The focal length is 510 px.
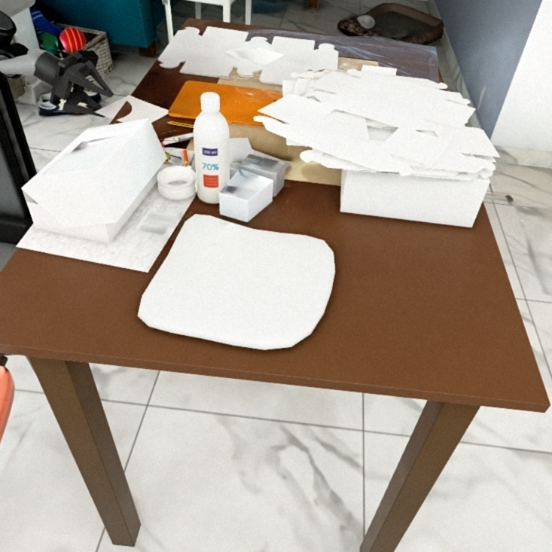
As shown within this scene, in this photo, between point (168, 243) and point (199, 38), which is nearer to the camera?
point (168, 243)

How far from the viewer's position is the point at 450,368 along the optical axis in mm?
632

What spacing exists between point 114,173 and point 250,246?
21.4cm

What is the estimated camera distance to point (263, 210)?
2.771 ft

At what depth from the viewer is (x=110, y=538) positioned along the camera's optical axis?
3.818ft

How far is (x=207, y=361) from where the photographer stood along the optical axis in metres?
0.623

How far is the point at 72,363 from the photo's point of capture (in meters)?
0.728

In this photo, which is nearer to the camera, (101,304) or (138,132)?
(101,304)

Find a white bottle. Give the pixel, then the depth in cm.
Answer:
(217, 172), 80.5 cm

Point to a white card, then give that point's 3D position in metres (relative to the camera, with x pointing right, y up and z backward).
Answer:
(143, 108), at (-0.274, 0.351, -1.072)

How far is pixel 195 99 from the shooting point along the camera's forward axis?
1.106 m

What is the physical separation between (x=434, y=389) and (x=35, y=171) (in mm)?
1358

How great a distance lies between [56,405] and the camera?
0.784m

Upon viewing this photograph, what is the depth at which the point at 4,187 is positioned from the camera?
148.0cm

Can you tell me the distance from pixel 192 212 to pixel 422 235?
37.5 centimetres

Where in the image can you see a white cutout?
(480, 140)

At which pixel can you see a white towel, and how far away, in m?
(131,238), 0.769 m

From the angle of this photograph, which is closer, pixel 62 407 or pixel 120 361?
pixel 120 361

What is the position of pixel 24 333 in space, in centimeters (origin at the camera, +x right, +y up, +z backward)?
(-30.4, -7.0, -64.1)

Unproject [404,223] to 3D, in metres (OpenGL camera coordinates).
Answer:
(0.215, 0.089, -0.841)

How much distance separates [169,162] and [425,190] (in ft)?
1.472

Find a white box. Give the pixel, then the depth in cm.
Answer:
(110, 171), 71.5 cm
